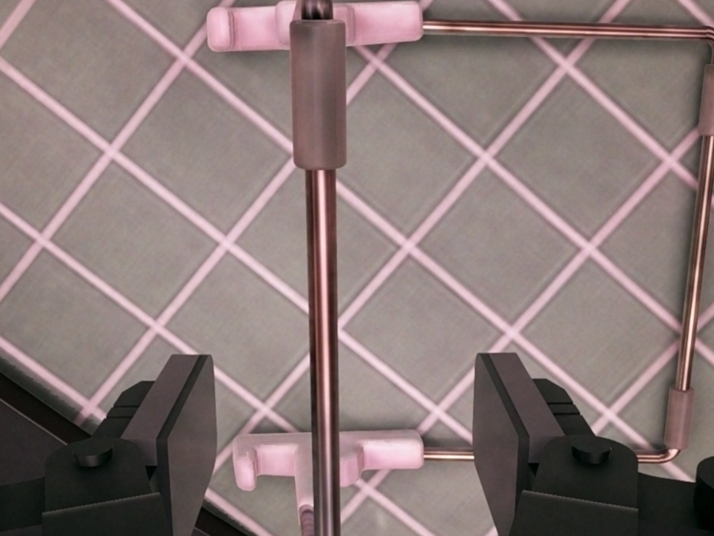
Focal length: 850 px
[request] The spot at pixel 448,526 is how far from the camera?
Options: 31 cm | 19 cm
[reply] 31 cm
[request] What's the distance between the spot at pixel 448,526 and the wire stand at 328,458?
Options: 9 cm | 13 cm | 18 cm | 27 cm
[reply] 18 cm
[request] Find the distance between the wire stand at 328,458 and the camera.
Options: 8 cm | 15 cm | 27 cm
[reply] 15 cm
